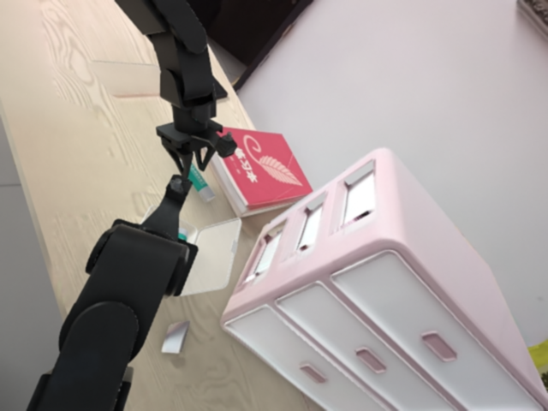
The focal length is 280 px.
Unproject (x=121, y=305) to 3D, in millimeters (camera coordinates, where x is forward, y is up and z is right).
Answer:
(207, -74, -113)

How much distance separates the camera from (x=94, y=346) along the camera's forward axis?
193mm

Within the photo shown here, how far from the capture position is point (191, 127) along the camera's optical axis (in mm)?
473

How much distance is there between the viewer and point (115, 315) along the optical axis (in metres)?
0.203

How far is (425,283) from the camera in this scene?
28.6cm

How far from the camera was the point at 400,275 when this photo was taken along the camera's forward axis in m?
0.302

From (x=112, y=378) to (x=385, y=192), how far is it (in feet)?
1.064

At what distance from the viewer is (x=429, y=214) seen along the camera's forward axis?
0.406 m

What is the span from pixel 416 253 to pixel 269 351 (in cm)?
31.1

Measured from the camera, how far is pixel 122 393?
0.198 m

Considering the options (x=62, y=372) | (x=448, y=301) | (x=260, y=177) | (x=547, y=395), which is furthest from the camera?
(x=260, y=177)

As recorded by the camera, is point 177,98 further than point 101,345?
Yes

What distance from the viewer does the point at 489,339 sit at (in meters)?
0.306

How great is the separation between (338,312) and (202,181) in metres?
0.356

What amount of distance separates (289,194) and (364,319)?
0.405 m

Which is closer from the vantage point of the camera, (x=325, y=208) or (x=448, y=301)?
(x=448, y=301)

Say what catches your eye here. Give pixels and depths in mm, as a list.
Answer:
- pink white drawer cabinet [340, 288]: 326 mm
- green glue stick [195, 177]: 558 mm

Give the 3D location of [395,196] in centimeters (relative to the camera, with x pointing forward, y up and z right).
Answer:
(34.1, 1.1, 14.8)
